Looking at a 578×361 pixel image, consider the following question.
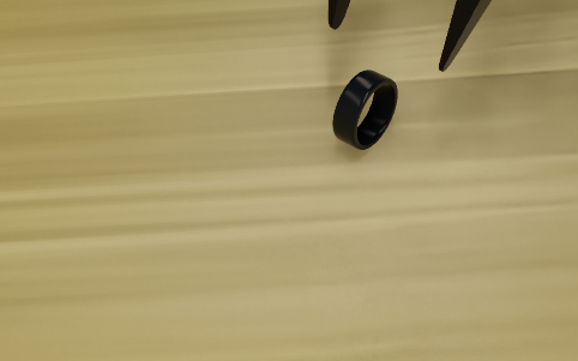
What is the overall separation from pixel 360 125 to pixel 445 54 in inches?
1.75

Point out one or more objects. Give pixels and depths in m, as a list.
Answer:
- black wide ring (385, 96): 0.275 m

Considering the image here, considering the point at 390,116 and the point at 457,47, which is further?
the point at 390,116

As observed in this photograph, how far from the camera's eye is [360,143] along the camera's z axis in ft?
0.879

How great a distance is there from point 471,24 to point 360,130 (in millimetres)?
52

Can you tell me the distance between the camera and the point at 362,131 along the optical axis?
10.90 inches

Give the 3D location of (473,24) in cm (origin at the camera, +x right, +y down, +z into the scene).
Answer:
(5.0, -4.2, 24.3)

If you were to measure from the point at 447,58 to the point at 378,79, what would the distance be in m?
0.025

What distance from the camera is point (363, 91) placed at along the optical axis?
0.258m

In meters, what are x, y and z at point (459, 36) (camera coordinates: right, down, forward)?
(0.046, -0.038, 0.239)

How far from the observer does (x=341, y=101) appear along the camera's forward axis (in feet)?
0.855

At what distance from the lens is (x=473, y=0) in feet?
0.761

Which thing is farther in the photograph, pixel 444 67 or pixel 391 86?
pixel 391 86

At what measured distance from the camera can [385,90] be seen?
0.273 meters

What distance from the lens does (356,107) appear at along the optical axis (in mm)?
258

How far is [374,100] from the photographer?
0.278 meters
